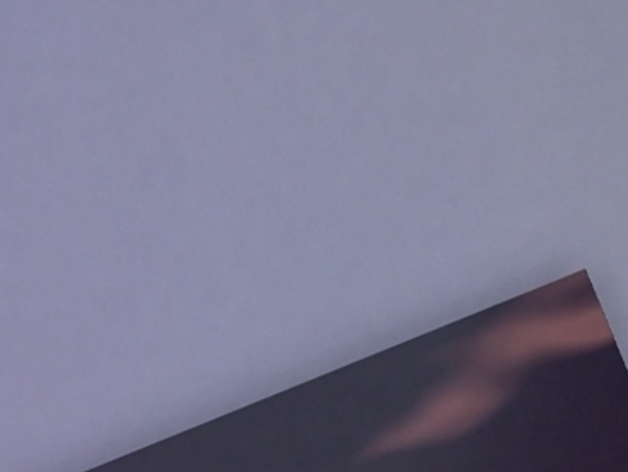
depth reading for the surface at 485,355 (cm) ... 17.8
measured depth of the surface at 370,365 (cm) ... 17.8
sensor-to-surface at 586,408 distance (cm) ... 17.8
